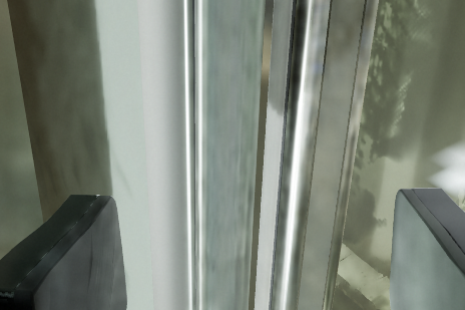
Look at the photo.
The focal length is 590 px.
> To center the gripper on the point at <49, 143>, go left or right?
left
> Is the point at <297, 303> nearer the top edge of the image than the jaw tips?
no
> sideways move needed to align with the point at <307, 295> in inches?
0.4 inches to the right
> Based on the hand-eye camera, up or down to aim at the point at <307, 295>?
down
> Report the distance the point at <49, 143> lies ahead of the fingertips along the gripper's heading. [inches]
9.8 inches
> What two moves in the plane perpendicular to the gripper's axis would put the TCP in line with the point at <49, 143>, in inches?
5.2 inches to the left / 1.5 inches down
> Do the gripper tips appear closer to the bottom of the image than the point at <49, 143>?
yes
